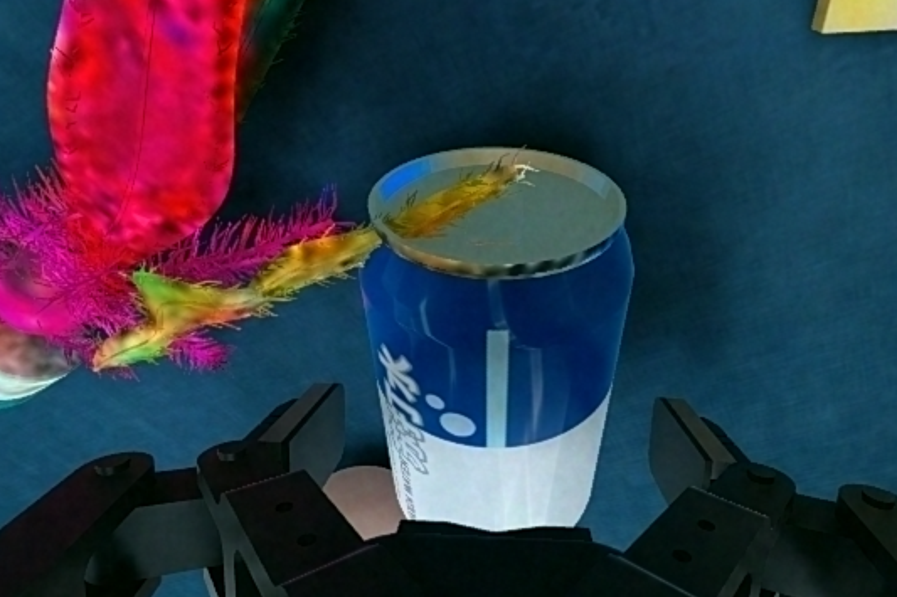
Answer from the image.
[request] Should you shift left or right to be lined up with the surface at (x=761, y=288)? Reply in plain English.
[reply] The surface at (x=761, y=288)? right.
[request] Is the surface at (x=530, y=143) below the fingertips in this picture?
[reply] No.
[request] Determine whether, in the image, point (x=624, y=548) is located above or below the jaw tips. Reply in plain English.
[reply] Point (x=624, y=548) appears below the jaw tips in the image.
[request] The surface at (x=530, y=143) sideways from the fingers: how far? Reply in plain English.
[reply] Roughly 0.9 cm to the right for the surface at (x=530, y=143).
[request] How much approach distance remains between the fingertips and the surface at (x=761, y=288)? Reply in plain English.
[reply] Close to 2.8 cm.
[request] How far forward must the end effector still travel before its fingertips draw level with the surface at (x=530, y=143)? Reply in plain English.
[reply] The surface at (x=530, y=143) is 0.8 cm ahead.
